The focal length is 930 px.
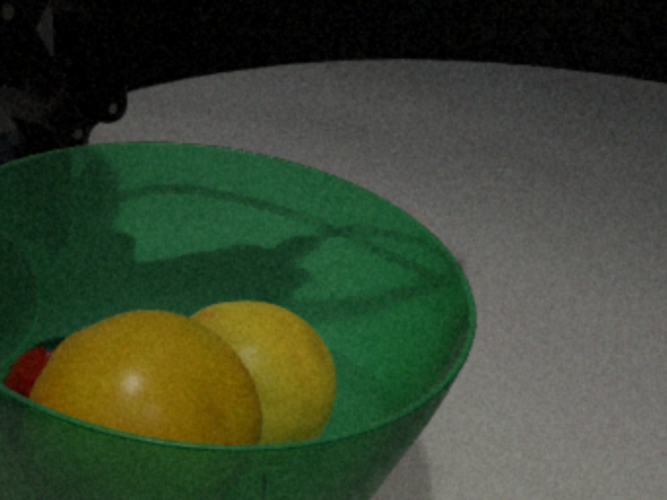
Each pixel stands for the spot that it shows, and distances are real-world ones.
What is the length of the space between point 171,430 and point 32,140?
6.12 inches

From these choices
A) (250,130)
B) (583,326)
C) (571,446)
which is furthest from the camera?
(250,130)

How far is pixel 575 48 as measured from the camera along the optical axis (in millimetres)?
1048

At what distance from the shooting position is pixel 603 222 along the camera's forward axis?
0.529 meters

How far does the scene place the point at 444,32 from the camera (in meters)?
1.158

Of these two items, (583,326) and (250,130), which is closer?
(583,326)

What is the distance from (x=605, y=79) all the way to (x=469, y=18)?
36.8 centimetres

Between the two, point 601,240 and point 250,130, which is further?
point 250,130

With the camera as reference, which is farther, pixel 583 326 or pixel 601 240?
pixel 601 240

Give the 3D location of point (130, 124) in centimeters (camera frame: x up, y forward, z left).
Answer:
(7.3, 54.3, 11.9)

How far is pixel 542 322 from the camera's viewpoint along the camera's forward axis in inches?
16.59

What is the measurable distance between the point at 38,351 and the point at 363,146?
0.332 meters

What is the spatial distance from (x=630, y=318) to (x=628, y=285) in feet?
0.110

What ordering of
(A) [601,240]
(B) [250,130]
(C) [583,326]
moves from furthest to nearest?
(B) [250,130] > (A) [601,240] > (C) [583,326]

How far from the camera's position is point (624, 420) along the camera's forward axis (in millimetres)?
366

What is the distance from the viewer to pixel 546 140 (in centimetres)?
63.5

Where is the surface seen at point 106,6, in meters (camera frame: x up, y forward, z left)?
(0.085, 0.321, 0.079)

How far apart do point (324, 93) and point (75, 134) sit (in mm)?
339

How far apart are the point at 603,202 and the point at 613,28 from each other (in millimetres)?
526

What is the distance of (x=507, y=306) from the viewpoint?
1.406 feet

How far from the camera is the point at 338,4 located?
4.132 feet

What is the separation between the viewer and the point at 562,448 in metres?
0.345

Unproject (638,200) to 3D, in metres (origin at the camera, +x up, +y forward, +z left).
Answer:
(0.030, 0.566, -0.185)
